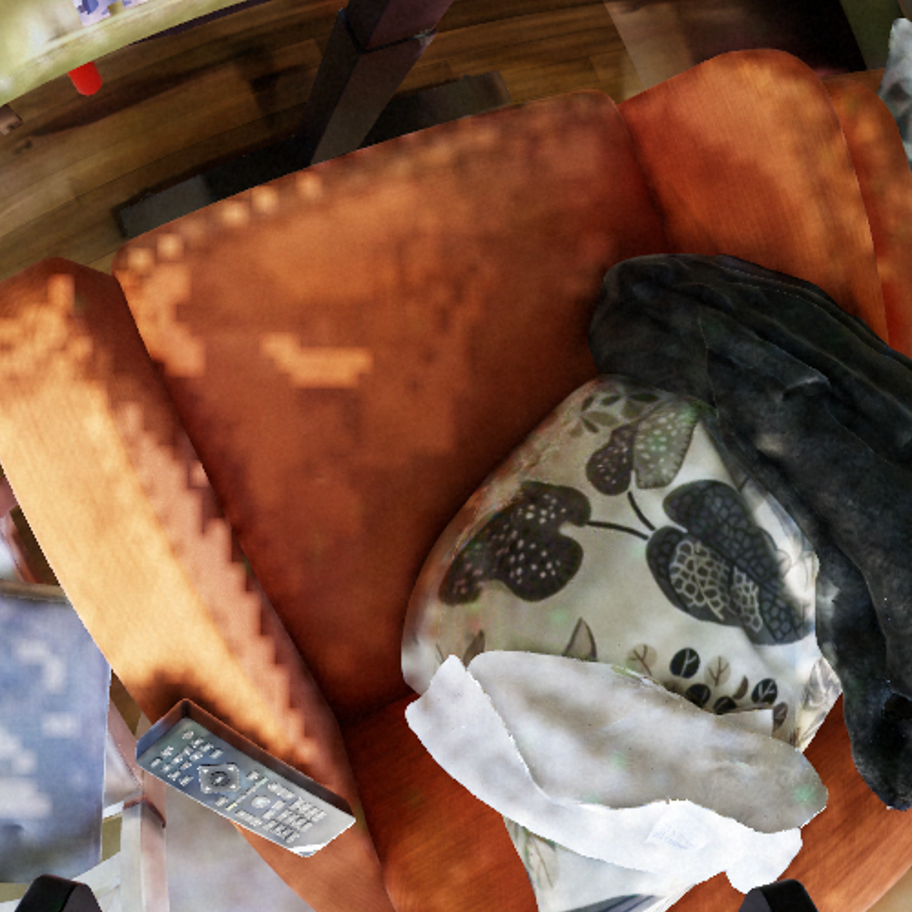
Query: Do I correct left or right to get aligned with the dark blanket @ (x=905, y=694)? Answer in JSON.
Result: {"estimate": "right"}
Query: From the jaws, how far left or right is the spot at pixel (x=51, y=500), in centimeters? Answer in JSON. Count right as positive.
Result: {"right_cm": -21.1}
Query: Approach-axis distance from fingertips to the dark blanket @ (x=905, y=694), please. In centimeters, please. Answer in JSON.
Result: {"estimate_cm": 17.0}
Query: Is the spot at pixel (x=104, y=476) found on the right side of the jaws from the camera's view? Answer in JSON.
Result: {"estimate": false}
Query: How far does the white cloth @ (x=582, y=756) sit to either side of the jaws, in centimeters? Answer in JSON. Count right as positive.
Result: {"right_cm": 9.8}
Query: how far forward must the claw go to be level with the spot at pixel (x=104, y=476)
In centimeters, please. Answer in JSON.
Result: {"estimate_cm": 26.5}
